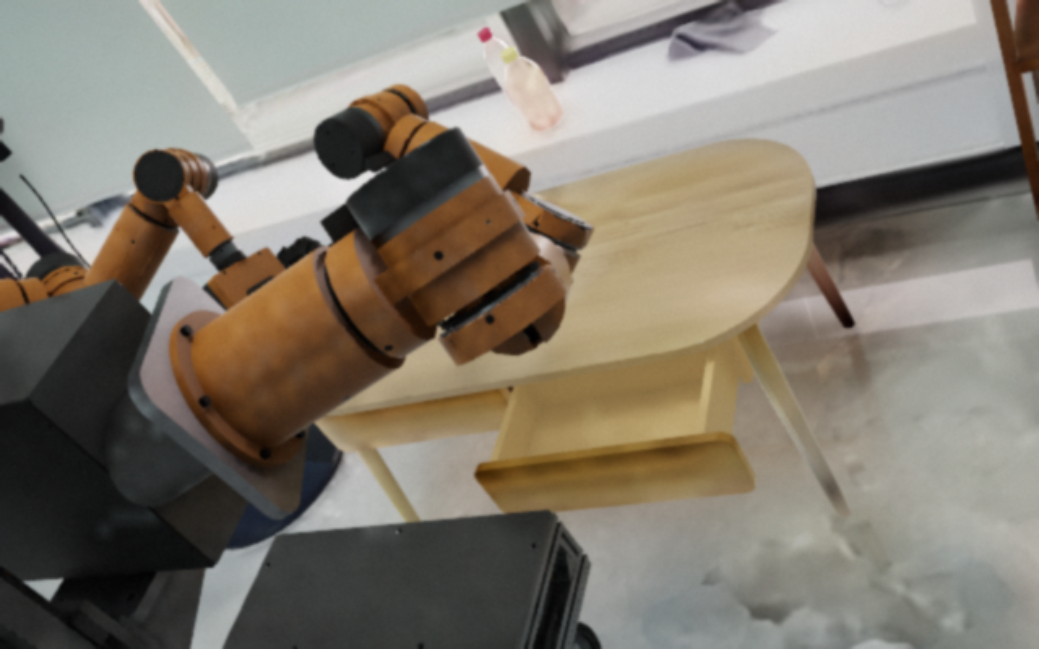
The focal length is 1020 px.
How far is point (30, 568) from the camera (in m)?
1.17
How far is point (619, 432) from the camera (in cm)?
155.5
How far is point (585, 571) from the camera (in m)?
1.50
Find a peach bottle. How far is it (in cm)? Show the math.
Location: (521, 81)
Endpoints: (505, 50), (554, 126)
Size in the image = sqrt((554 - 505)^2 + (126 - 50)^2) = 90 px
True size ≈ 20.0 cm
Depth = focal length * true size / size in the image = 1020 * 20.0 / 90 = 226.7 cm
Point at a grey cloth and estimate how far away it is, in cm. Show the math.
Location: (752, 23)
Endpoints: (670, 41), (777, 26)
Size in the image = sqrt((777 - 670)^2 + (41 - 26)^2) = 108 px
True size ≈ 23.5 cm
Depth = focal length * true size / size in the image = 1020 * 23.5 / 108 = 221.9 cm
